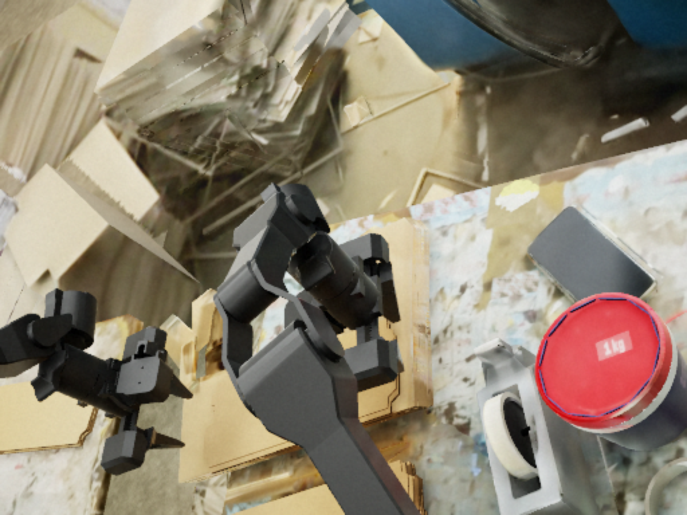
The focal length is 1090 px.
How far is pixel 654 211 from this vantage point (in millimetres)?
1192

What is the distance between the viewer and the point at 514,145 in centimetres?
239.3

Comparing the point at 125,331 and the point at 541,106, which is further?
the point at 541,106

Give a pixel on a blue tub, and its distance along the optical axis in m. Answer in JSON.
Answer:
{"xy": [647, 432], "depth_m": 1.009}

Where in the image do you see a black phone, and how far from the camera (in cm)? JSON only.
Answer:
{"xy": [566, 254], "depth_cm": 123.0}

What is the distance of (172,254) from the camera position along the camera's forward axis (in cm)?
302.1

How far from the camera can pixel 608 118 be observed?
2.259m

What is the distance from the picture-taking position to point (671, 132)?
2.140 metres

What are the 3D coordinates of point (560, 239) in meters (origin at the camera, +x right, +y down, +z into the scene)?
(0.247, -0.021, 1.246)

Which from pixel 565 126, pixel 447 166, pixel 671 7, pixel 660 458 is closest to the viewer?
pixel 660 458

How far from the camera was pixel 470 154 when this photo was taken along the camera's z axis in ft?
8.091

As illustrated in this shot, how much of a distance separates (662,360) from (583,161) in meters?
1.334

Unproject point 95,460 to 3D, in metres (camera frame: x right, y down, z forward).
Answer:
(-0.364, 0.299, 1.607)

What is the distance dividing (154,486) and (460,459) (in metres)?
1.552

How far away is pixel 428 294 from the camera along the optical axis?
4.396 ft

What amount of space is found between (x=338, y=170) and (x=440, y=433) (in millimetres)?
1569

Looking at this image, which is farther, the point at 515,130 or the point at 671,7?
the point at 515,130

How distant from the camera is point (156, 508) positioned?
100.63 inches

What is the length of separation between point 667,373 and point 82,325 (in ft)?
2.321
